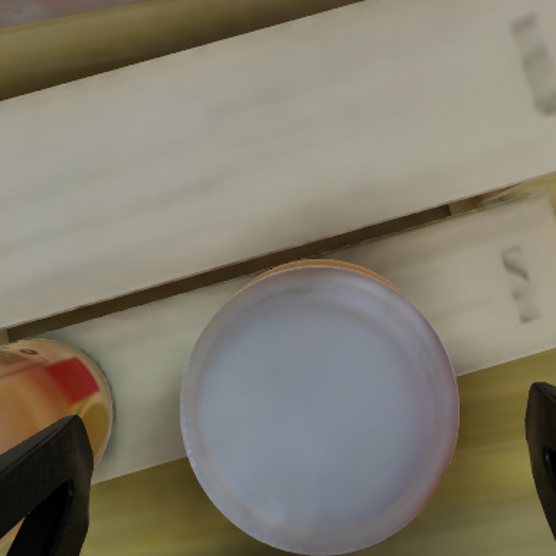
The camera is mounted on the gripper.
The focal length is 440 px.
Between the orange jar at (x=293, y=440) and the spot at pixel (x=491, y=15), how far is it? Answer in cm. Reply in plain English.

I get 13.2 cm.

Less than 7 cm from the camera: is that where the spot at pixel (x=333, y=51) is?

No

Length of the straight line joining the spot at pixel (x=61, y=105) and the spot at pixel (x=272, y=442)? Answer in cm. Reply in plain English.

approx 11.6 cm

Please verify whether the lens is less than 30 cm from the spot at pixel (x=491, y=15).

Yes

